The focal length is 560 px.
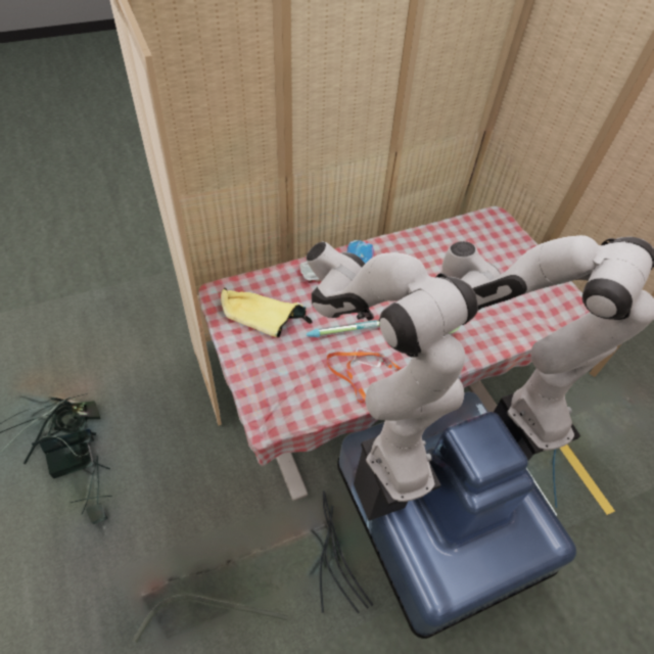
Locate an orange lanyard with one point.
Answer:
(365, 356)

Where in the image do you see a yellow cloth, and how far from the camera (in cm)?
[274,315], 198.8 cm

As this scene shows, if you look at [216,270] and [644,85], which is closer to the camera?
[644,85]

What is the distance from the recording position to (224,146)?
2.026 metres

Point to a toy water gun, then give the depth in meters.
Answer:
(371, 324), 1.992 meters

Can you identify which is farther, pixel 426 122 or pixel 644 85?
pixel 426 122

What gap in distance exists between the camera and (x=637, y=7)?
186.0 centimetres

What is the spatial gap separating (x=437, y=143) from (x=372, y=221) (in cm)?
44.2

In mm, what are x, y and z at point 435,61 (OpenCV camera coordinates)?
(411, -1001, 2119)

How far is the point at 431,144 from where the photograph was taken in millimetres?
2440

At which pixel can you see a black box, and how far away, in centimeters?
[58,468], 234.1 centimeters

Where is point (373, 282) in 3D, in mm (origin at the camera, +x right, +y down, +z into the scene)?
(104, -100, 1257)

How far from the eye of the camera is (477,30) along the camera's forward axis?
2.104 meters

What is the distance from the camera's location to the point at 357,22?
6.125ft

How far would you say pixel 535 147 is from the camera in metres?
2.398

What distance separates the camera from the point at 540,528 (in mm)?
1967

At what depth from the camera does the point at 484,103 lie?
242.4cm

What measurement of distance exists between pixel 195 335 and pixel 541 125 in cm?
169.5

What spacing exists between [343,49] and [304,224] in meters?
0.745

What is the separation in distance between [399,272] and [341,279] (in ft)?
1.050

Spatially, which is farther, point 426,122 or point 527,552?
point 426,122
